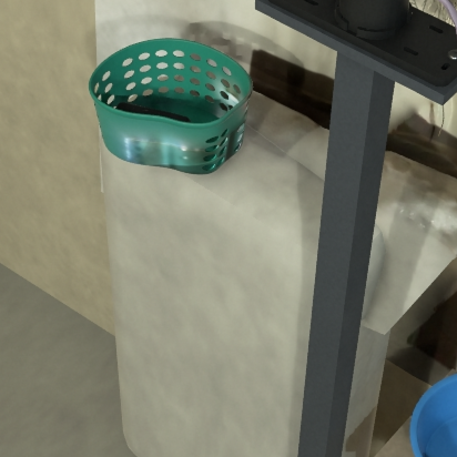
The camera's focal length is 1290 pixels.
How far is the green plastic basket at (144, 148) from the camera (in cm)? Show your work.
Real size ≈ 20.6 cm
Edge pixels: (88, 88), (246, 117)
Size in the image = √((246 − 88)² + (117 − 88)²) = 161 px
Depth = focal length × real size ÷ size in the image = 1290 × 20.6 ÷ 161 = 165.1 cm
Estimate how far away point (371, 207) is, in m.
1.355
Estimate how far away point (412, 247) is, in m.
1.621
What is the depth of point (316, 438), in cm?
165.4
